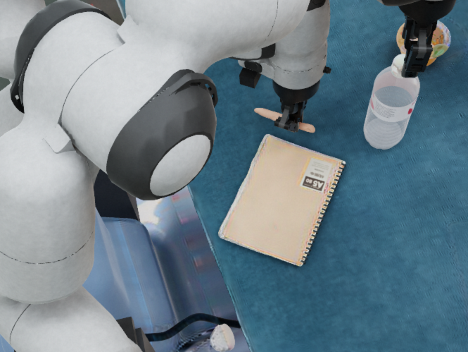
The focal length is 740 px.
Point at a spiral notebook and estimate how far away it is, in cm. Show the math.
Pixel: (261, 214)
Opposite edges: (242, 183), (322, 216)
Size in pixels = √((322 - 242)² + (216 - 183)²) = 87 px
Actual size ≈ 15.1 cm
Depth = focal length · actual size / size in pixels = 740 · 15.1 / 87 = 128.4 cm
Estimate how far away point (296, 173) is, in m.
1.299
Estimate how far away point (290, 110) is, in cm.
119.9
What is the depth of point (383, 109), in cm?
117.4
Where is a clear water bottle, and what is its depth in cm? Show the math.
Pixel: (388, 97)
Opposite edges: (369, 102), (410, 116)
Size in pixels = √((410 - 369)² + (116 - 102)²) = 43 px
Actual size ≈ 6.7 cm
Depth = focal length · actual size / size in pixels = 740 · 6.7 / 43 = 115.3 cm
